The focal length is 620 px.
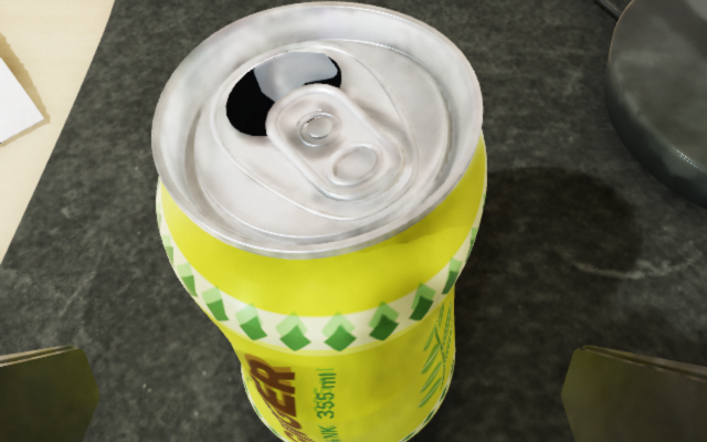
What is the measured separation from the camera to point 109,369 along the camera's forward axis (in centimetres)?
20.3

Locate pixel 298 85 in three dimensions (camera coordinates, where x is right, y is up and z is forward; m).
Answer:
(-0.010, 0.024, 0.110)

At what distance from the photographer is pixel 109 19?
29.3 cm

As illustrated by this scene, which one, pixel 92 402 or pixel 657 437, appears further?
pixel 92 402

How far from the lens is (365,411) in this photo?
12.2 centimetres

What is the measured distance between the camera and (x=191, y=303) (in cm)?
21.4

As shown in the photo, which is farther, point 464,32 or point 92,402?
point 464,32

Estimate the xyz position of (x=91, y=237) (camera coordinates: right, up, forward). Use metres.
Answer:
(-0.097, -0.006, 0.230)

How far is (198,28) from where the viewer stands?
0.944ft

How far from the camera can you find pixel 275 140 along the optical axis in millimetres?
103

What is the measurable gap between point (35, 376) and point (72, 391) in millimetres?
11

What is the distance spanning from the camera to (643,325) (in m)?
0.205

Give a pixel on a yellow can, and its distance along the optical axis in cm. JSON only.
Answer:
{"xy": [367, 117], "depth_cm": 10.3}

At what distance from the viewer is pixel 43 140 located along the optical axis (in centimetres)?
25.9

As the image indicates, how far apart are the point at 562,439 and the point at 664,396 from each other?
0.131m

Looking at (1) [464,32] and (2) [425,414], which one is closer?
(2) [425,414]

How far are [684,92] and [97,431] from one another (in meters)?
0.231

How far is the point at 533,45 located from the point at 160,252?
7.11 inches
